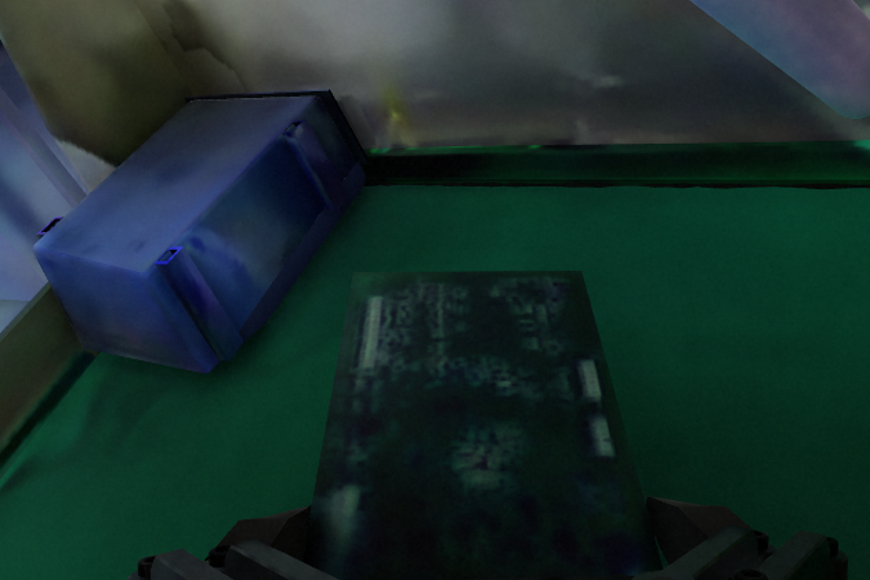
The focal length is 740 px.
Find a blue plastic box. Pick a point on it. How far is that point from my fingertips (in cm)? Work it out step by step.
Where the fingertips would meet: pixel (477, 501), depth ≈ 23.2 cm
Blue plastic box: pixel (194, 221), depth ≈ 42.3 cm
Ahead = object depth - fingertip depth = 42.3 - 23.2 = 19.1 cm
Right of the fingertips ≈ -16.2 cm
Down from the fingertips ≈ -12.7 cm
Total distance = √(ahead² + right² + down²) = √(19.1² + (-16.2)² + (-12.7)²) = 28.1 cm
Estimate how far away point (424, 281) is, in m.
0.312
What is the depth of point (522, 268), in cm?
42.3
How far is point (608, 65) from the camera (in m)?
0.415
